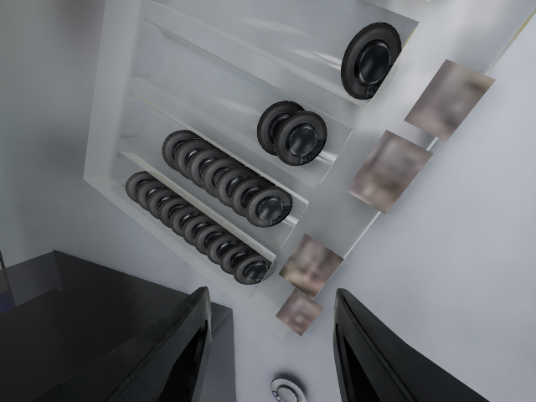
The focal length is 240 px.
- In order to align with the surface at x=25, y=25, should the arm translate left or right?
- left
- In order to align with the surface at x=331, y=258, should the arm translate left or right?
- right
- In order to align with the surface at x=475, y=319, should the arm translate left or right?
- right
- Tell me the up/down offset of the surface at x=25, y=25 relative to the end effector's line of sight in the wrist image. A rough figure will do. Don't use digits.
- fourteen centimetres up
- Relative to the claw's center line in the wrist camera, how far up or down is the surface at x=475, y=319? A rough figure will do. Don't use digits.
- four centimetres down
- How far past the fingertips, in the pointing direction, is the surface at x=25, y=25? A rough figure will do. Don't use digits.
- twenty-one centimetres
